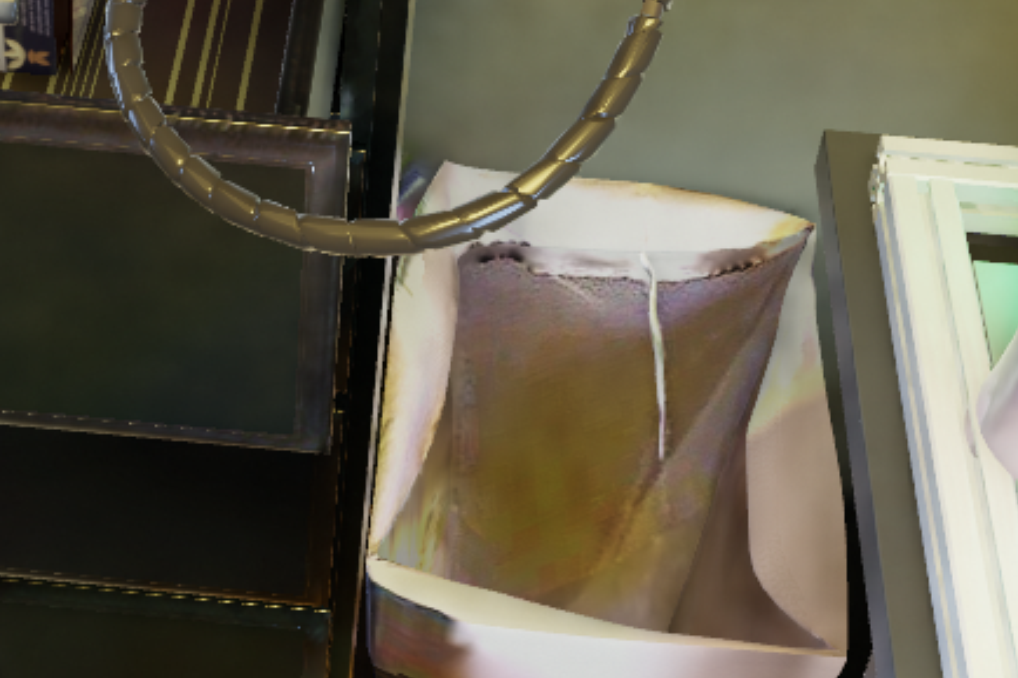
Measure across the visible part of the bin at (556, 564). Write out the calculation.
Physical size ≈ 34.9 cm
Endpoints: (366, 564), (846, 564)
Size in the image = 846 − 366 = 480 px
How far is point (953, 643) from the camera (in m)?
1.055
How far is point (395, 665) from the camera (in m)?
1.632
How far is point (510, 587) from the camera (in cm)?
214.9
